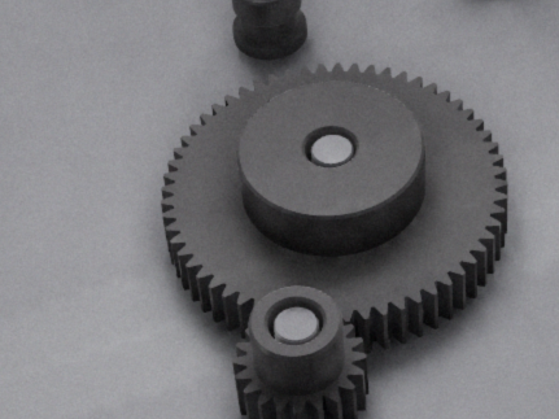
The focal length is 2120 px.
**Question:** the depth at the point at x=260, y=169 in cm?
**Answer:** 37.5 cm.

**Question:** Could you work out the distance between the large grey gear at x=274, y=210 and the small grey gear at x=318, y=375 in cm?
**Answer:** 3.4 cm.

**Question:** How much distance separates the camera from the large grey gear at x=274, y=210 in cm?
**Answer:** 37.0 cm.

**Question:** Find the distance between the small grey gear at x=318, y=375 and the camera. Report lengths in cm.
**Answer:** 35.1 cm.

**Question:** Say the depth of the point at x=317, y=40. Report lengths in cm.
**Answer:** 42.4 cm.

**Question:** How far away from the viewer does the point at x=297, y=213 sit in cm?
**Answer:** 36.8 cm.

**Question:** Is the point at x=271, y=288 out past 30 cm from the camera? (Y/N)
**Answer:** Y.

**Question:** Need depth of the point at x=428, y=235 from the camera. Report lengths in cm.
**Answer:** 37.6 cm.

